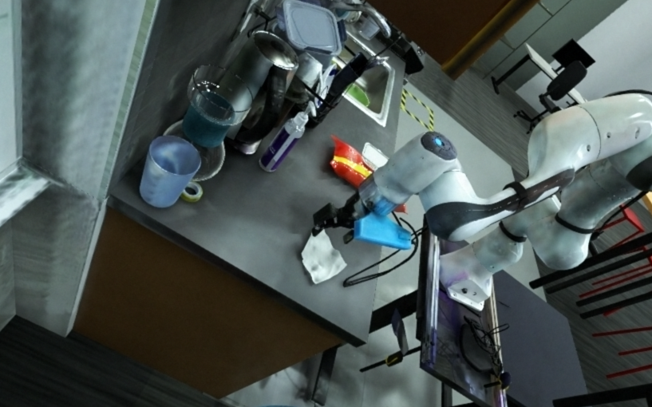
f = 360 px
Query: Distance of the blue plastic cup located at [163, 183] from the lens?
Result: 61.3cm
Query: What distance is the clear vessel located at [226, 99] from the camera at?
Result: 69.8cm
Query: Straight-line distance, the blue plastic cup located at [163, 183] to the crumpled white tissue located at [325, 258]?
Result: 40.4cm
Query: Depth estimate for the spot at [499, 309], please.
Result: 138.0cm
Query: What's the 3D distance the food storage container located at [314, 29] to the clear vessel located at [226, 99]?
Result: 49.9cm
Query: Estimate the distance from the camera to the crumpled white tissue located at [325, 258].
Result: 85.5cm
